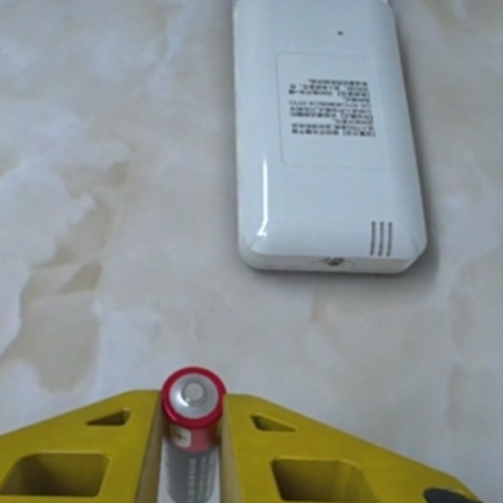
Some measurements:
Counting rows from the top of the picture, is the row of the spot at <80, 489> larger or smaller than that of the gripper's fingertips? larger
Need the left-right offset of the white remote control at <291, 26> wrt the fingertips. right by 28 millimetres
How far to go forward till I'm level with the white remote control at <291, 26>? 141 millimetres
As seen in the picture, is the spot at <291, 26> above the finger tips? yes
